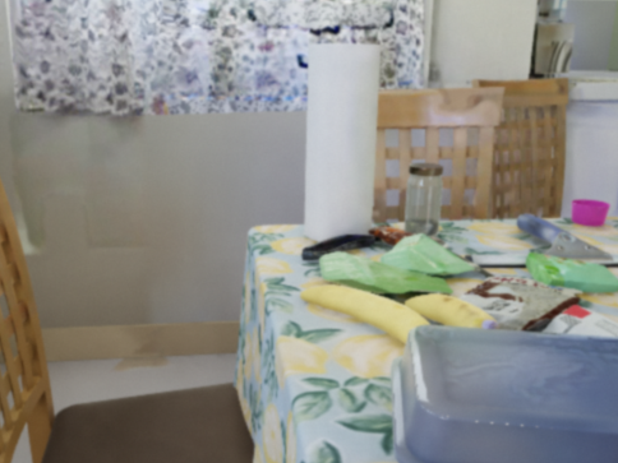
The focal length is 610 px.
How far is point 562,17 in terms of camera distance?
7.226 ft

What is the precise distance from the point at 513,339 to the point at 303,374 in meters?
0.18

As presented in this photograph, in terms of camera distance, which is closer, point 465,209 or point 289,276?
point 289,276

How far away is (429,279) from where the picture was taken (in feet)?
2.39

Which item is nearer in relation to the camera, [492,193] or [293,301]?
[293,301]

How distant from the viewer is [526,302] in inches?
25.71

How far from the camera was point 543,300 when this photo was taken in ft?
2.19

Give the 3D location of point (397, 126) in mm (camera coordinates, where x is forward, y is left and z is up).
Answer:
(1352, -194, 229)

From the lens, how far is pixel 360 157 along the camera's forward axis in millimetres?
868

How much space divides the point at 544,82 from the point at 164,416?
64.23 inches

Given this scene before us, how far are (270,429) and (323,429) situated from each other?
0.18 m

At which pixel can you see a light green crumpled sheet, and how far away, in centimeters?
(433, 258), 77.8 centimeters

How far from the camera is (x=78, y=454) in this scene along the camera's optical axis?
881mm

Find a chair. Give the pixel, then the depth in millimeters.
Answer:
(155, 458), 875 millimeters

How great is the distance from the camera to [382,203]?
4.435ft

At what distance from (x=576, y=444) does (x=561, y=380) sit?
0.06m

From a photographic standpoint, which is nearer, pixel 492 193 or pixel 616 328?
pixel 616 328

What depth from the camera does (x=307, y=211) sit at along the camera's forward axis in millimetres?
917

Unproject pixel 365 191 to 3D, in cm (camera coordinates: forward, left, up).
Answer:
(88.9, -8.2, 5.7)

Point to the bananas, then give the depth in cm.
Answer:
(436, 309), 63.6 cm

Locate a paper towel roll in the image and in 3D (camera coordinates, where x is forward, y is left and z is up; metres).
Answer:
[328, 147], at (0.863, -0.028, 0.118)
